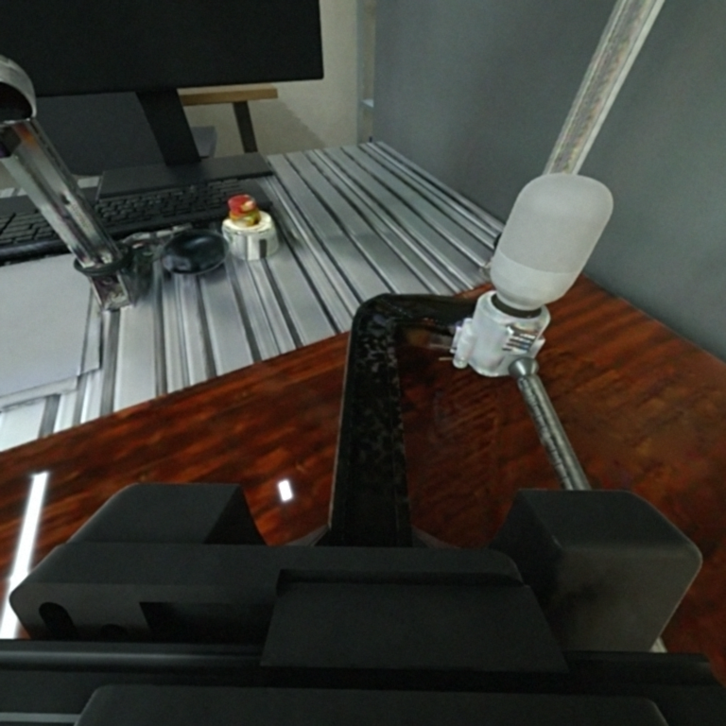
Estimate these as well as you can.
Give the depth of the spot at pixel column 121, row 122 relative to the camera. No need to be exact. About 93 cm.
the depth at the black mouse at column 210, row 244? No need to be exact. About 34 cm.
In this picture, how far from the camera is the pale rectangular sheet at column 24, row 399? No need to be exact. About 25 cm.
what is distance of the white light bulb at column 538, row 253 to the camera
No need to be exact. About 16 cm.
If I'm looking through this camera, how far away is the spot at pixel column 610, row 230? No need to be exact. About 35 cm.
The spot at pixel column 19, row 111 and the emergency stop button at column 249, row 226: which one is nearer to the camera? The spot at pixel column 19, row 111.
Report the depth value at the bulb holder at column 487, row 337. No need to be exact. About 21 cm.
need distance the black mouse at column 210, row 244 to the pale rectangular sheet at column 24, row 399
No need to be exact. About 21 cm.
